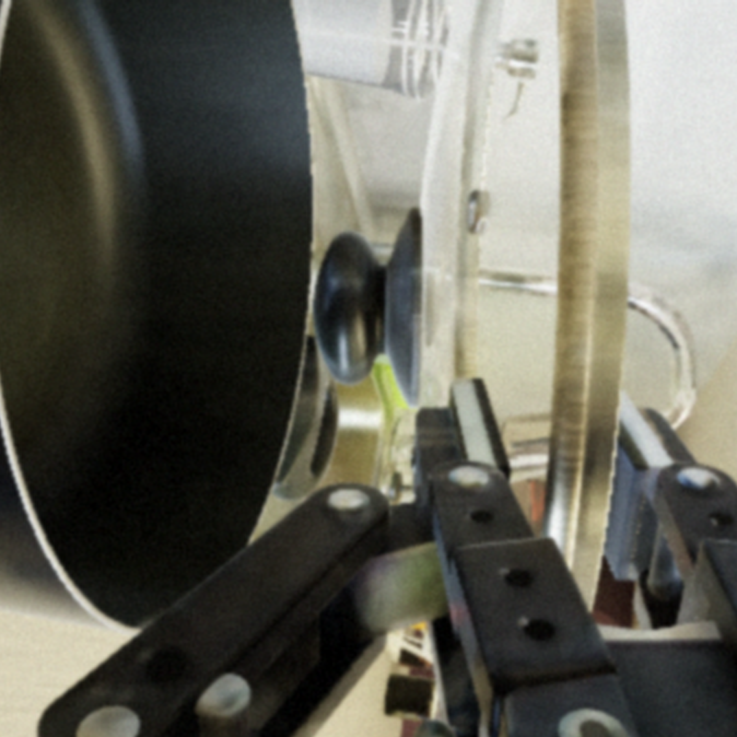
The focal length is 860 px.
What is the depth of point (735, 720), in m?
0.088
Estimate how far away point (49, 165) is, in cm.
36.2
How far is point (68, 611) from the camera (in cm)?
22.4
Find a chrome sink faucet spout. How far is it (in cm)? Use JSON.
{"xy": [676, 418], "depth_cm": 87.3}
